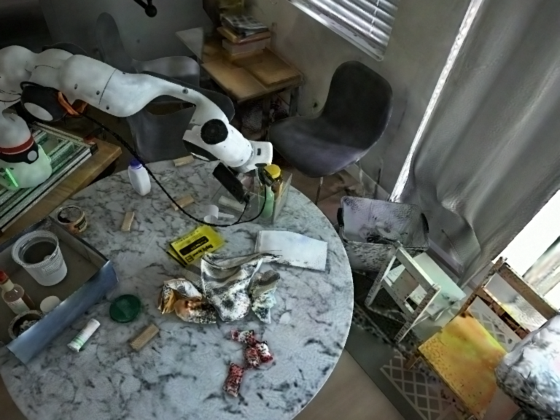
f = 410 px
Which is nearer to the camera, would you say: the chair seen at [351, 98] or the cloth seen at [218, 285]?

For the chair seen at [351, 98] versus the cloth seen at [218, 285], closer to the camera is the cloth.

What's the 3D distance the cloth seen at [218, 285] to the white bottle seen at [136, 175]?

From the cloth seen at [218, 285] to the white bottle seen at [136, 175] it is 0.50 m.

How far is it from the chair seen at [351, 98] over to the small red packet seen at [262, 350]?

In the real scene, the chair seen at [351, 98] and the small red packet seen at [262, 350] are separated by 1.54 m, point to point.

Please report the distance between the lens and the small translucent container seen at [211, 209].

The small translucent container seen at [211, 209] is at a depth of 1.37 m.

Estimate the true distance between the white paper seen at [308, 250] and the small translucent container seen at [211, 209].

A straight line from the white paper seen at [308, 250] to the small translucent container seen at [211, 209] would be 0.35 m long.

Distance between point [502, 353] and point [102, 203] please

Point [502, 353] and point [102, 203] sit about 1.71 m from each other.

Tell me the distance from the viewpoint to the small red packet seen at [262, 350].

The camera is separated from the small red packet seen at [262, 350] by 1.10 m.

